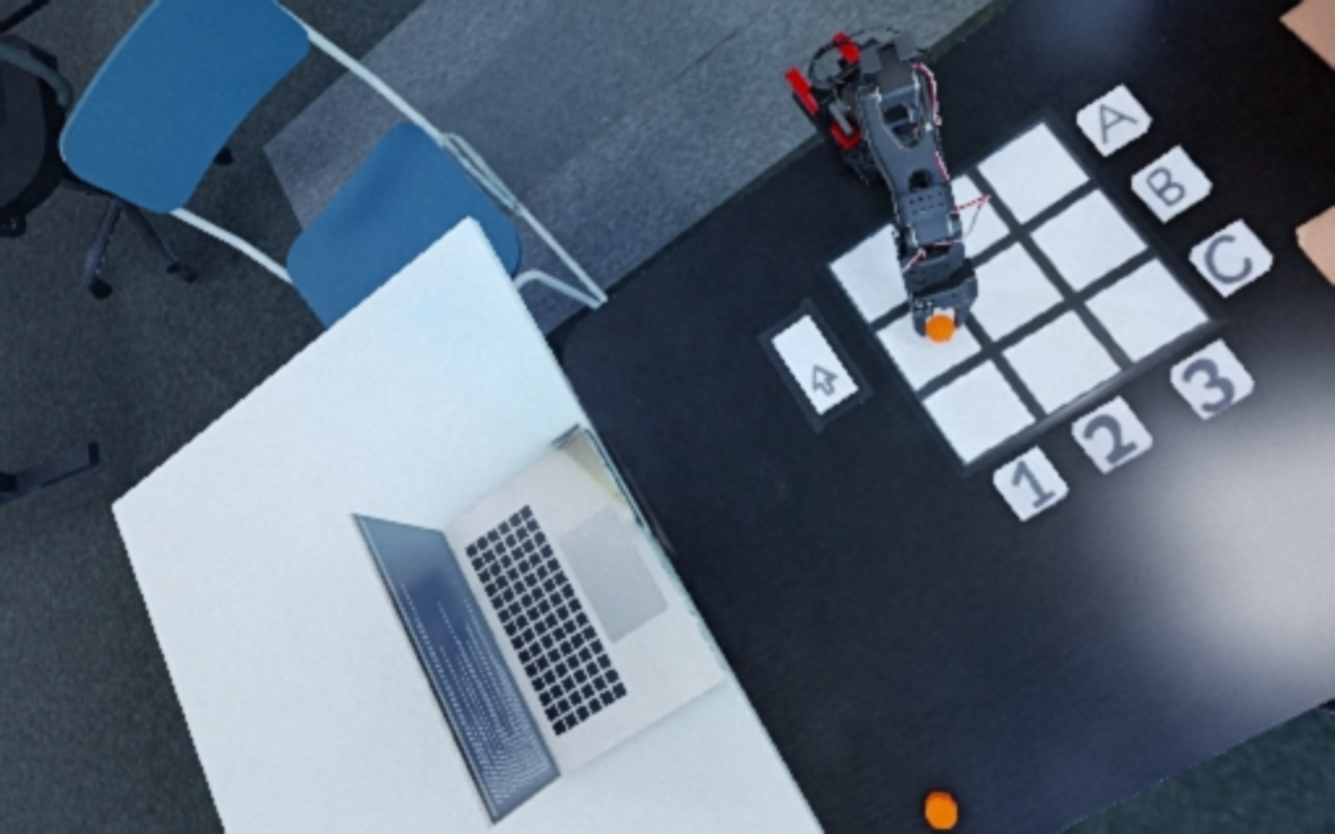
[INFO] the silver laptop width across: 31 centimeters
